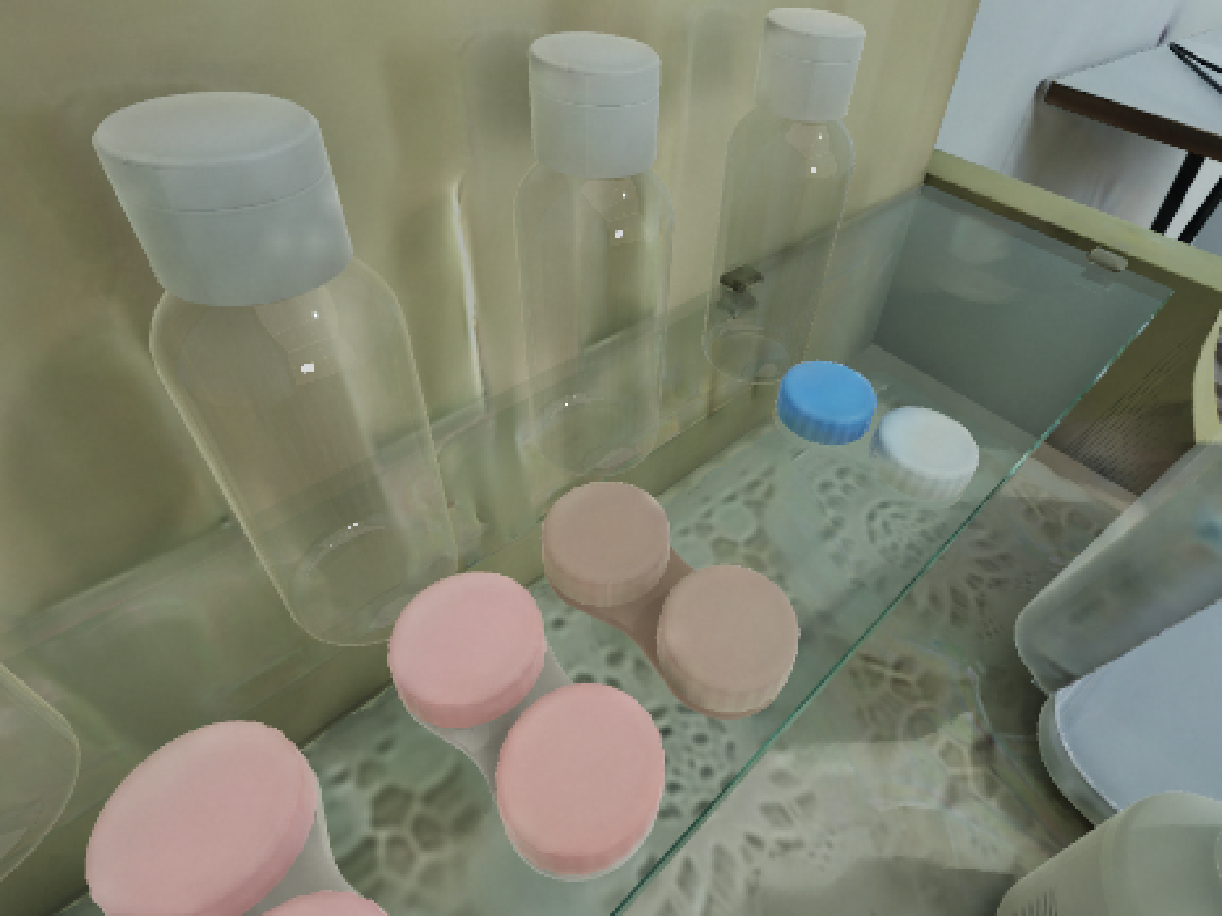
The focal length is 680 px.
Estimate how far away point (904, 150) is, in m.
0.296
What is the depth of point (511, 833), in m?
0.103
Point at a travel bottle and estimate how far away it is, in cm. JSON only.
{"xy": [611, 399], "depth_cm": 14.9}
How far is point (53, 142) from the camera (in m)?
0.097
